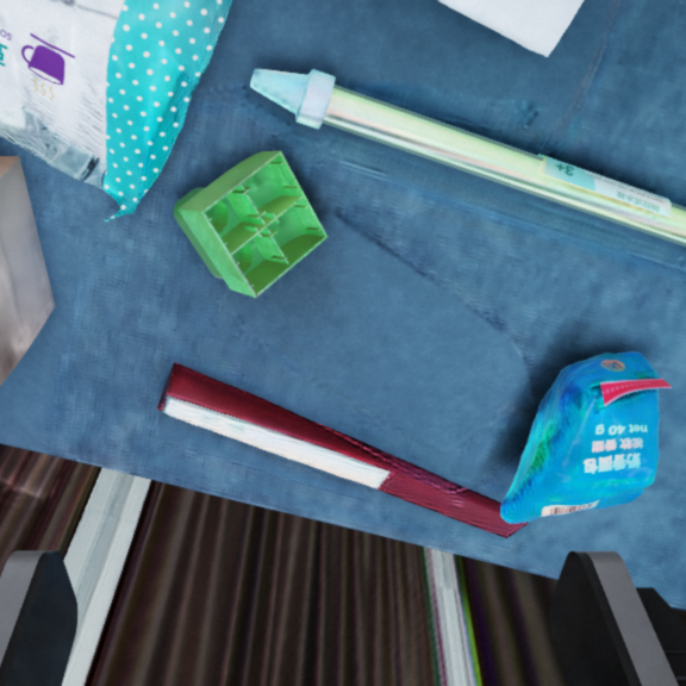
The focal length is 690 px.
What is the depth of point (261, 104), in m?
0.410
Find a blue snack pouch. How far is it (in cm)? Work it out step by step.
Location: (616, 436)
Opposite edges: (569, 513), (631, 351)
Size in pixels = √((631 - 569)² + (513 - 351)²) = 173 px
Real size ≈ 12.1 cm
Depth = focal length · real size / size in pixels = 690 · 12.1 / 173 = 48.3 cm
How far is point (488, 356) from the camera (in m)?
0.505
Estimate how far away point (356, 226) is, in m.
0.452
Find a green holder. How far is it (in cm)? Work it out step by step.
Location: (239, 225)
Opposite edges: (200, 257), (305, 197)
Size in pixels = √((305 - 200)² + (257 - 197)²) = 121 px
Real size ≈ 7.8 cm
Depth = focal length · real size / size in pixels = 690 · 7.8 / 121 = 44.5 cm
